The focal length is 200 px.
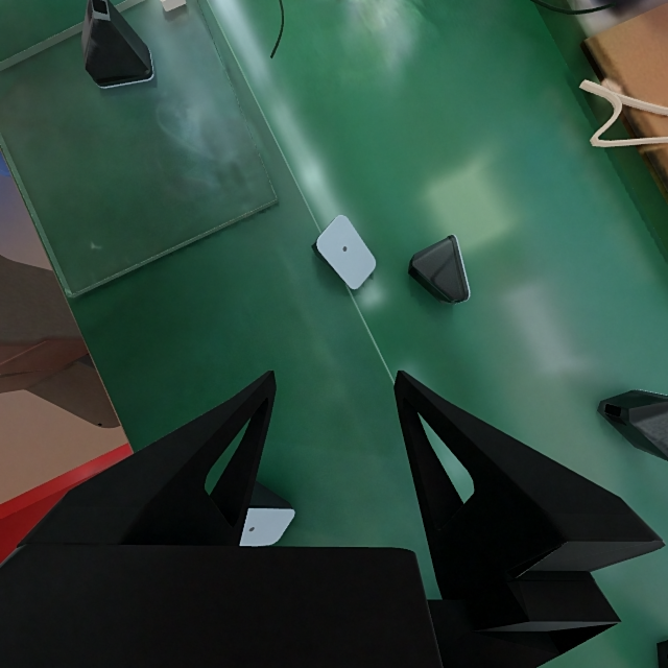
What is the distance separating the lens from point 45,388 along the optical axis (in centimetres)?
57.1

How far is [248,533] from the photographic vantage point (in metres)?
0.20

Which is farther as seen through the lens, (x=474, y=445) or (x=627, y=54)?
(x=627, y=54)

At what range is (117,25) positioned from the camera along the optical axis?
0.21m

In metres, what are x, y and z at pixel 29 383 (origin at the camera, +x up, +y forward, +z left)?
(-0.135, 0.541, 0.826)

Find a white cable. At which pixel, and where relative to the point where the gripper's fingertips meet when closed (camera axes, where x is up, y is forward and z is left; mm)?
(619, 98), offset (287, 108, -316)

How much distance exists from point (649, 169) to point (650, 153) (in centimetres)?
1.6

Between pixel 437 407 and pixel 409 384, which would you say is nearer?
pixel 437 407

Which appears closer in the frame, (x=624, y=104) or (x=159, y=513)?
(x=159, y=513)

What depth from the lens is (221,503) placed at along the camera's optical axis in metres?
0.08

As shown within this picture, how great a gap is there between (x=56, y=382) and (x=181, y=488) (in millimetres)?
927

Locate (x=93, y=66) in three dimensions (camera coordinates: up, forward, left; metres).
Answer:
(0.302, 0.225, 0.272)

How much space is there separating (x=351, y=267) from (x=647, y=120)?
0.38 meters

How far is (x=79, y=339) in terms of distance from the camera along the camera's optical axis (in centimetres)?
40.6

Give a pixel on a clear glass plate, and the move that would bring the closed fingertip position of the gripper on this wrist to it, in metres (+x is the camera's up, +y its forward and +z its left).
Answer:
[105,176], offset (0.213, 0.124, 0.273)

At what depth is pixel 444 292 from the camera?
0.21m

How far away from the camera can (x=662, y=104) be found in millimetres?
225

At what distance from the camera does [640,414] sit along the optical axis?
0.680ft

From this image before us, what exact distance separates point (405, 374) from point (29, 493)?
69.7 cm

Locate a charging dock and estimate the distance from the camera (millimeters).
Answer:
(338, 251), 206 millimeters
